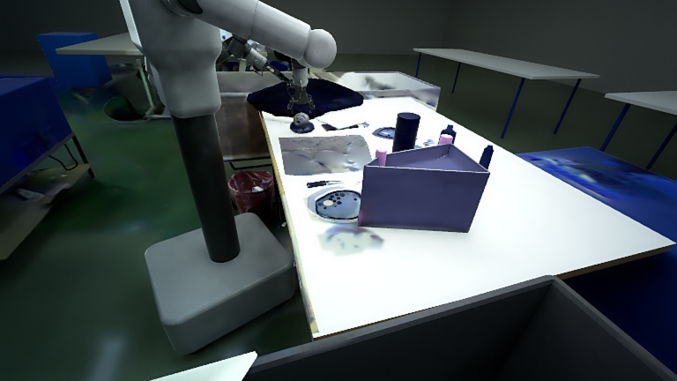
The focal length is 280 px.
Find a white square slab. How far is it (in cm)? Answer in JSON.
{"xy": [334, 122], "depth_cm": 135.2}
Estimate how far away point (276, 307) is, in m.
1.293
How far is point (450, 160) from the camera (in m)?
0.744
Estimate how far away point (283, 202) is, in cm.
79.7
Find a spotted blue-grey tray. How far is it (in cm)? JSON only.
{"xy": [347, 212], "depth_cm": 76.4}
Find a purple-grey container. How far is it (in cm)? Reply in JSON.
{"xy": [412, 190], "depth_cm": 65.9}
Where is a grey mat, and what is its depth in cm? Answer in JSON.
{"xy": [307, 162], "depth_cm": 101.0}
